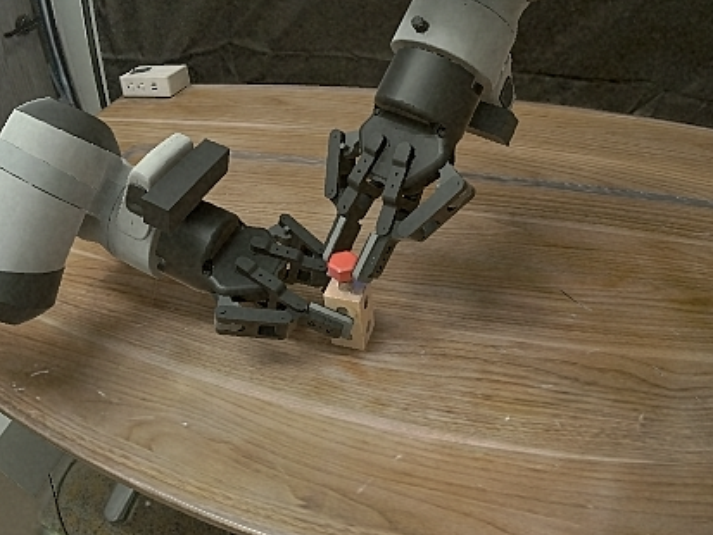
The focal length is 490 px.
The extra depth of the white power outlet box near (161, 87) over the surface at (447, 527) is 57.9 centimetres.
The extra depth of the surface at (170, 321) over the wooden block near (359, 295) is 7.4 centimetres.
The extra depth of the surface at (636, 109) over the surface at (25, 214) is 44.1 centimetres.
